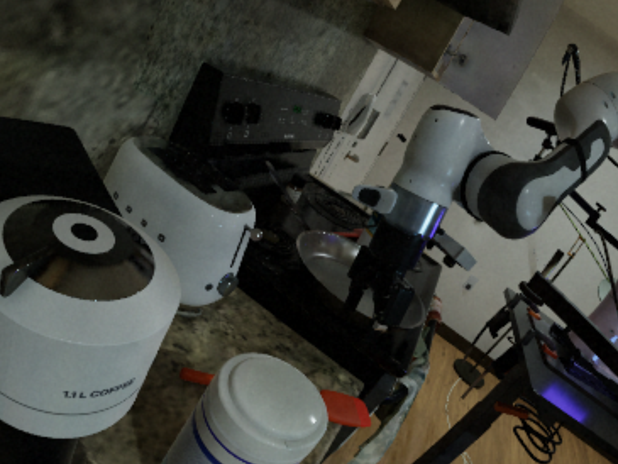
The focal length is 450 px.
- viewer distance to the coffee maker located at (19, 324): 18.3 cm
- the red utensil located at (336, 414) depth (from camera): 67.8 cm
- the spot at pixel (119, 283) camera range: 22.8 cm
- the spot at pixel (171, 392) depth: 56.3 cm
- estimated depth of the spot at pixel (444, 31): 131.9 cm
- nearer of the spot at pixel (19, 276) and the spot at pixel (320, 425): The spot at pixel (19, 276)
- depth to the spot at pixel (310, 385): 39.0 cm
